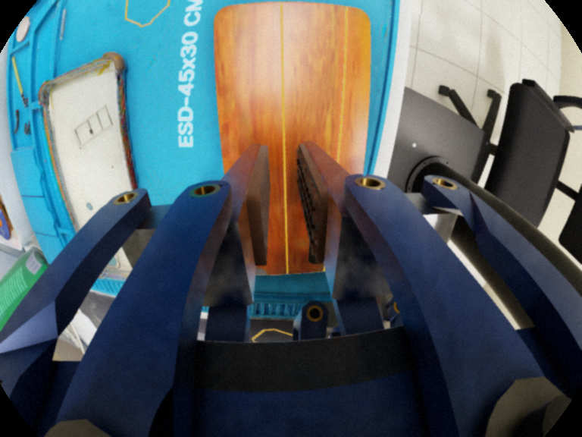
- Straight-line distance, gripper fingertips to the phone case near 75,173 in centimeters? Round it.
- 15 cm.
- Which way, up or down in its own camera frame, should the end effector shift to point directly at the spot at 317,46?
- Up.
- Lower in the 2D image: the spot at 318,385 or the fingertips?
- The spot at 318,385.
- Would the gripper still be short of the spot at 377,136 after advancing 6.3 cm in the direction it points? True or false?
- False.
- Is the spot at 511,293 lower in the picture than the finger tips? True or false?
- True.
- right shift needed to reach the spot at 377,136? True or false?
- True.
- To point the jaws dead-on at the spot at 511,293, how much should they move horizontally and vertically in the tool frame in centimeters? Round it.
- 39 cm right / 21 cm down.
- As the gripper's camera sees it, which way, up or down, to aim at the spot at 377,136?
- Up.
